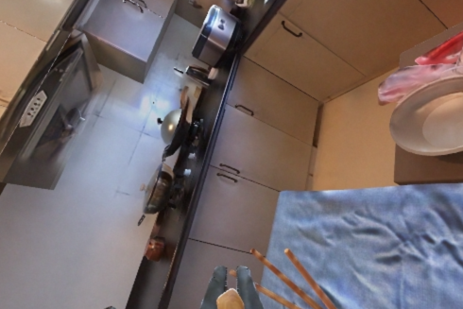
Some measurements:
Determine the vertical component, in the gripper camera image, of the wooden chopstick at pixel (312, 303)'s offset from the gripper's pointing line. Give it in cm. Number only. Count up as positive. -> -16
The wooden chopstick at pixel (312, 303), relative to the gripper: left side or right side? -> right
depth of the wooden chopstick at pixel (312, 303)
Give it in cm. Number only. -> 24
